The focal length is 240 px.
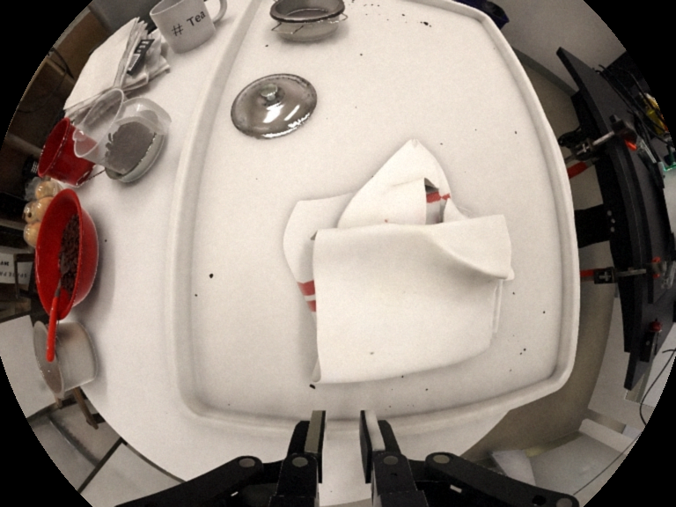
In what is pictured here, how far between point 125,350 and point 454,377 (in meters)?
0.367

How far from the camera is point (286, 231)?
0.669 ft

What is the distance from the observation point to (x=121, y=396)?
186 millimetres

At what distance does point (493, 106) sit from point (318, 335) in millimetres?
340

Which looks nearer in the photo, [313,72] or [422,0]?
[313,72]

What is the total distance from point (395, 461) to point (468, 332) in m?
0.126

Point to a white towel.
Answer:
[425, 263]

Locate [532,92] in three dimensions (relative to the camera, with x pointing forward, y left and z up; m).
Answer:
(0.217, -0.282, 0.233)

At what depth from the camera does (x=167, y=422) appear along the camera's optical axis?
187 millimetres

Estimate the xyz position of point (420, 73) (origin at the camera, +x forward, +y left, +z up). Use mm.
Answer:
(234, -103, 225)

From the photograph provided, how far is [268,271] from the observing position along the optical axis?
8.06 inches

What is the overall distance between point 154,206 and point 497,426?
1572 millimetres

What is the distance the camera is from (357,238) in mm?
149

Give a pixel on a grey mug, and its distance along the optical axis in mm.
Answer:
[183, 30], 195 mm

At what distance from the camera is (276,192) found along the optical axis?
0.212 metres

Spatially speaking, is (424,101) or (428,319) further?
(424,101)

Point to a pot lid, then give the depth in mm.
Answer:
(268,112), 208 mm

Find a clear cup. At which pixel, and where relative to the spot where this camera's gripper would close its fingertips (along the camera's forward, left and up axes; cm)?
[118,123], offset (3.3, 21.1, 21.3)

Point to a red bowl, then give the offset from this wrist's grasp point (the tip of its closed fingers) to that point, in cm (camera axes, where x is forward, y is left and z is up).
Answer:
[69, 203], offset (6.7, 35.6, 15.5)

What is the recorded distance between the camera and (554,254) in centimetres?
21.6

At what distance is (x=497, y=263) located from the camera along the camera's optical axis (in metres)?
0.128

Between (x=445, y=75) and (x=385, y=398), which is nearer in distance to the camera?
(x=385, y=398)
